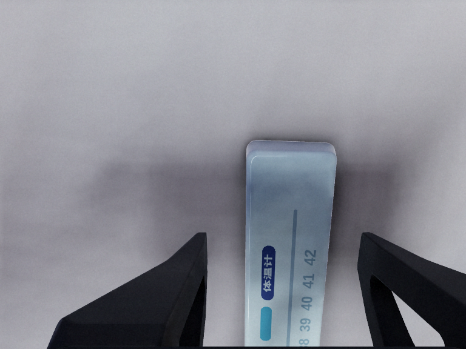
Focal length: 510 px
### Tell me the sideways distance I'd have to cover to line up with the surface at [40, 199]. Roughly is fine.
Left 0.08 m.

### what correction lines the end effector up with the surface at [238, 4]? horizontal and vertical
Roughly is fine.
Left 0.01 m, up 0.07 m.

### If I'm looking through this camera, how far away is the surface at [40, 199]? Roughly is fine.
0.18 m.

